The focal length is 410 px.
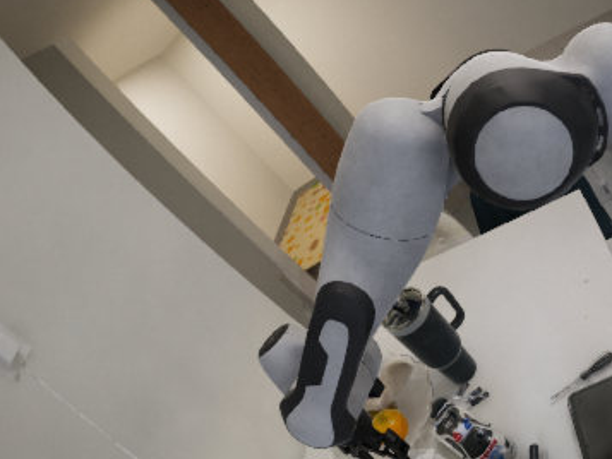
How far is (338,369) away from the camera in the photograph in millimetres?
398

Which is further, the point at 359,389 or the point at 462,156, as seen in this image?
the point at 359,389

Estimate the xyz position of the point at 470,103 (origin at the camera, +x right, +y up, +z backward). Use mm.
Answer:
(103, 84, -240)

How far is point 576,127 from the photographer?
0.697ft

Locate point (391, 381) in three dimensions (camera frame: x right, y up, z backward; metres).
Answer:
(0.182, -0.330, -0.829)

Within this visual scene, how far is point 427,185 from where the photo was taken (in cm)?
33.1

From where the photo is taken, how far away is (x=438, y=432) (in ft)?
2.32

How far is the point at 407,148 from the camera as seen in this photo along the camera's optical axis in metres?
0.32

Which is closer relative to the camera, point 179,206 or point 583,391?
point 583,391

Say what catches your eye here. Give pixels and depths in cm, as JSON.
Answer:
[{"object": "dark grey tumbler", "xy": [434, 345], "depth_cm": 73.0}]

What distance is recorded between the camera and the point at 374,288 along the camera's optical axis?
0.37 meters

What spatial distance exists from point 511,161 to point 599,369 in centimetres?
61.6

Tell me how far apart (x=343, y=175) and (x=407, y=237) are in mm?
79

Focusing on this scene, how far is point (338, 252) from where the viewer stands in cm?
38.2

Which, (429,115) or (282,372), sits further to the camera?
(282,372)

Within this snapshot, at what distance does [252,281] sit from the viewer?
2490 mm

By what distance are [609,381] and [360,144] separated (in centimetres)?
61.6

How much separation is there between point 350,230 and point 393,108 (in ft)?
0.38
